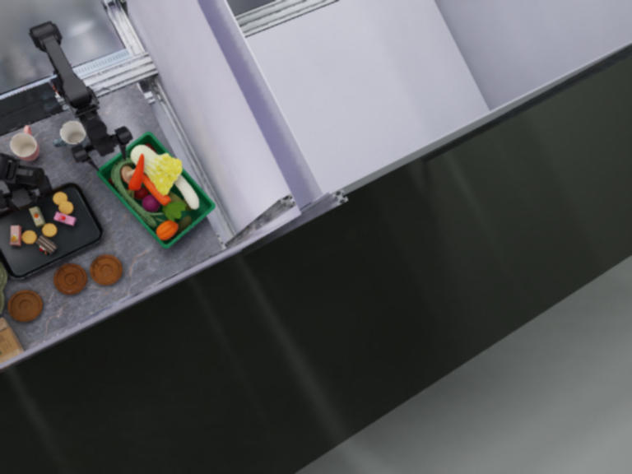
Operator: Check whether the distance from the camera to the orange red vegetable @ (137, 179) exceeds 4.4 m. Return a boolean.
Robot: False
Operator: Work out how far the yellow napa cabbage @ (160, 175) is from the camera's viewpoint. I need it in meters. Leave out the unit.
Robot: 2.10
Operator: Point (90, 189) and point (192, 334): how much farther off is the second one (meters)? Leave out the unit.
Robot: 0.78
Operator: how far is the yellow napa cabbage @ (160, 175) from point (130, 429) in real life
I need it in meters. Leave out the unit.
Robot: 1.37
